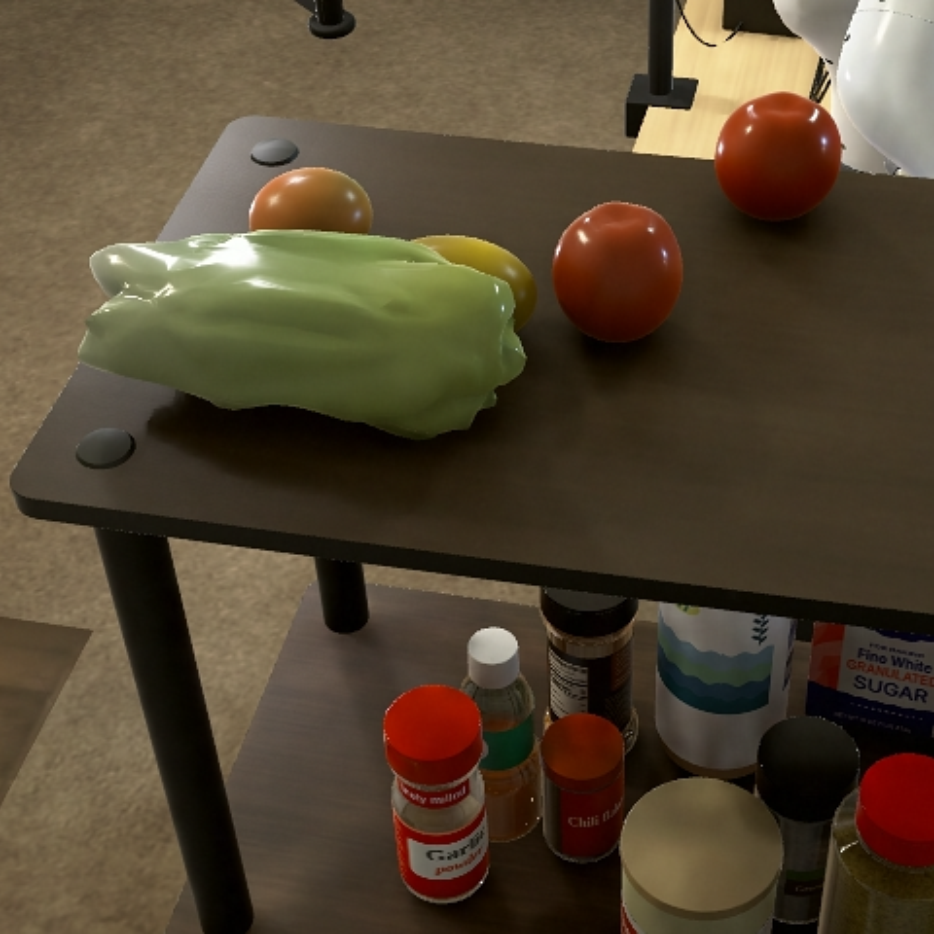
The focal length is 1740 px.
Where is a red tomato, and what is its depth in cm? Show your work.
Position in the image: (761, 137)
Endpoints: (714, 155), (842, 155)
Span in the image = 842 − 714 = 128 px
Real span ≈ 6.0 cm
Depth = focal length × real span / span in the image = 1740 × 6.0 / 128 = 81.6 cm
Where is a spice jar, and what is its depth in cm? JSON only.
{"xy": [901, 857], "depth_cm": 81.9}
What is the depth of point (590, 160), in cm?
87.3
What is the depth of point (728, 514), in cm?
68.4
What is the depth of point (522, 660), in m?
1.089
